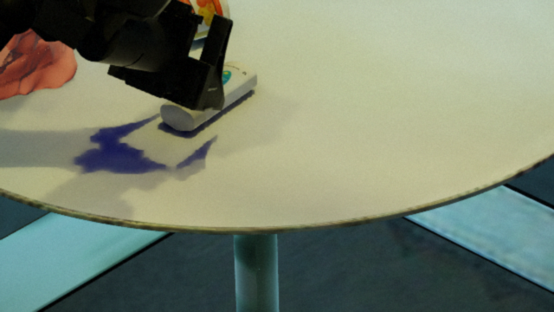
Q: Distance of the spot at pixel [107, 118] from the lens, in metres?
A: 2.08 m.
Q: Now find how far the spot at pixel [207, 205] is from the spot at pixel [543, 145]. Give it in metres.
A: 0.37 m.
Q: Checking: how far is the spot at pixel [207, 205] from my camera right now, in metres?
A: 1.93 m.
